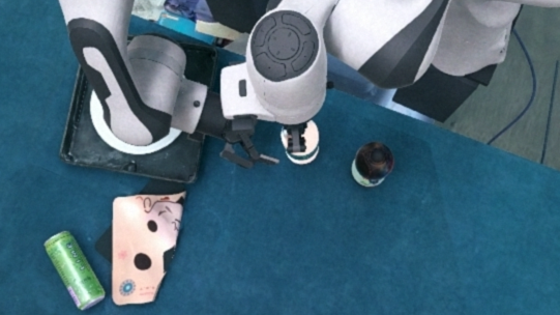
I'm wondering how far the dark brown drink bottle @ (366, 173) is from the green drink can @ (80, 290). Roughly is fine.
About 57 centimetres apart.

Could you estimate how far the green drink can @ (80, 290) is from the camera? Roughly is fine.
Its depth is about 114 centimetres.

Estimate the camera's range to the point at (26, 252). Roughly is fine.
Estimated at 122 centimetres.

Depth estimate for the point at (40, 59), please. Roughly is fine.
It's 128 centimetres away.

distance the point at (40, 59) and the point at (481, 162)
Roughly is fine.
Roughly 92 centimetres in a straight line.

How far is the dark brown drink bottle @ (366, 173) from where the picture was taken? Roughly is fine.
Maybe 105 centimetres.

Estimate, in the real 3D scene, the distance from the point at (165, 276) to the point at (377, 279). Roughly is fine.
About 41 centimetres apart.

